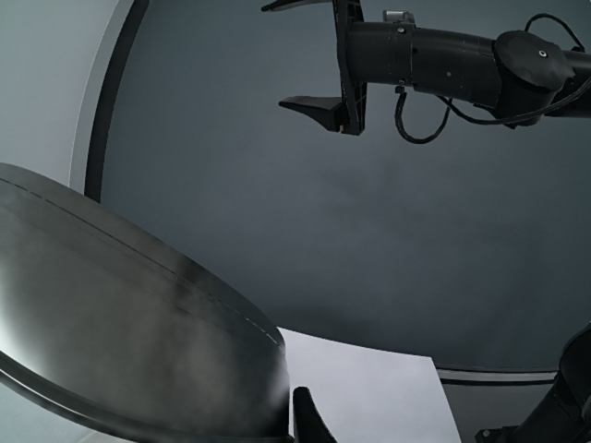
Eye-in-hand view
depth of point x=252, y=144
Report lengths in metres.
About 0.606 m.
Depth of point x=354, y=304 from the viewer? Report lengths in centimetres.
About 58.0 cm.
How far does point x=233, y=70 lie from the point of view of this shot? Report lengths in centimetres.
About 60.1 cm.
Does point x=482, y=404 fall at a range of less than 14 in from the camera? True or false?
False.
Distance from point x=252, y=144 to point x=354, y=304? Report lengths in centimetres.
About 45.5 cm.
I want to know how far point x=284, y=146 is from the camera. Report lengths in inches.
About 23.1 in.
